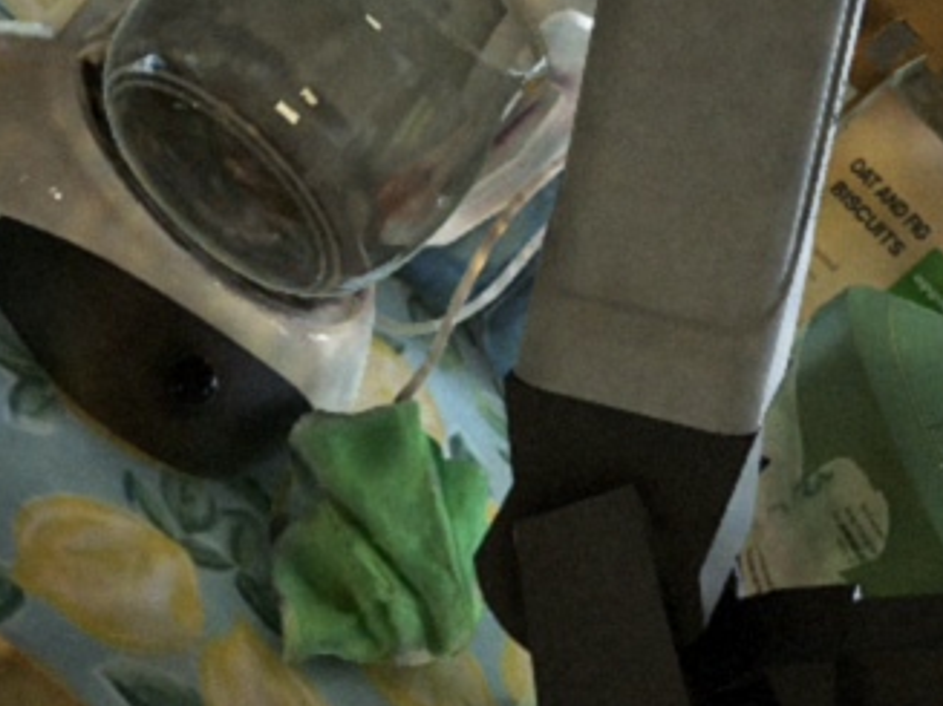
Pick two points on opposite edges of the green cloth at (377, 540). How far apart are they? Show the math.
Actual span ≈ 9.4 cm
Endpoints: (374, 662), (381, 406)
Span in pixels = sqrt((381 - 374)^2 + (662 - 406)^2) = 256 px
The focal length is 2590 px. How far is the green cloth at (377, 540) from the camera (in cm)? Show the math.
Distance = focal length * actual span / span in pixels = 2590 * 9.4 / 256 = 95.1 cm
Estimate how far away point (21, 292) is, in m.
0.925
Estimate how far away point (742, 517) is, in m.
0.618
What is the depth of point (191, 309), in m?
0.936
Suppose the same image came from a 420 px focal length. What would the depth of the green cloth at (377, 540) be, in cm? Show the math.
Distance = focal length * actual span / span in pixels = 420 * 9.4 / 256 = 15.4 cm
